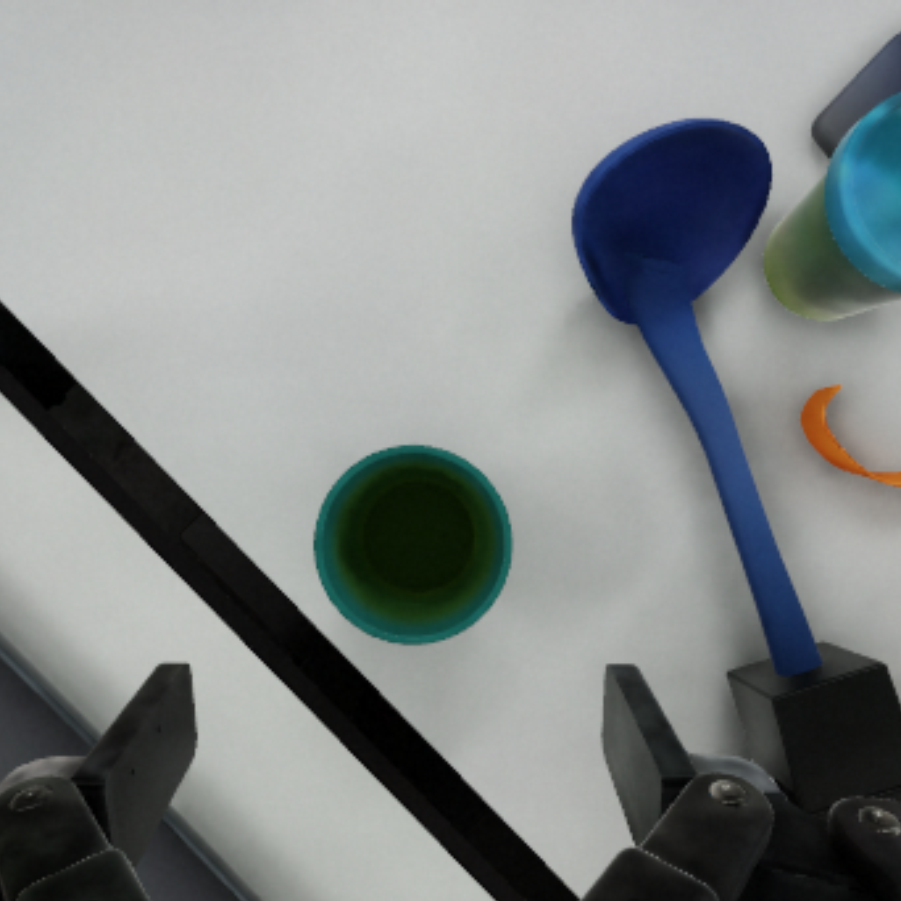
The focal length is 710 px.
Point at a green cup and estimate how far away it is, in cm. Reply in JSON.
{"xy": [436, 578], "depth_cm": 30.7}
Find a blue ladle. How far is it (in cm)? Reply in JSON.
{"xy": [691, 212], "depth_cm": 29.5}
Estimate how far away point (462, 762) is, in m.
0.306
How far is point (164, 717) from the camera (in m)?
0.132
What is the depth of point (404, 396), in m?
0.315
